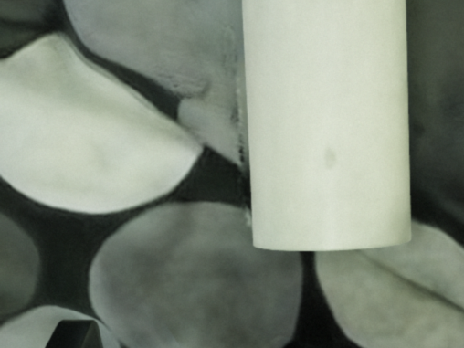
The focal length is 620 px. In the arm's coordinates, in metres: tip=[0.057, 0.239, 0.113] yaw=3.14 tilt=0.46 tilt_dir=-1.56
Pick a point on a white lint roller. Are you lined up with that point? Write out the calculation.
White lint roller: pixel (311, 151)
Going straight down, the gripper lands at: (297, 242)
Offset right in the picture ≈ 0.005 m
Offset up in the picture ≈ 0.037 m
Picture right, in the arm's axes = (cos(yaw), sin(yaw)) = (cos(3.14), sin(3.14)) = (-1.000, 0.002)
Picture up, in the arm's axes = (-sin(yaw), cos(yaw)) = (-0.002, -1.000)
Move = offset right * picture right + offset up * picture up = 0.005 * (-1.000, 0.002) + 0.037 * (-0.002, -1.000) = (-0.005, -0.037) m
New position = tip + move = (0.057, 0.239) + (-0.005, -0.037) = (0.052, 0.202) m
Length of the move = sqrt((-0.005)^2 + (-0.037)^2) = 0.037 m
Lined up (within 0.02 m)? 0.037 >= 0.02, so no
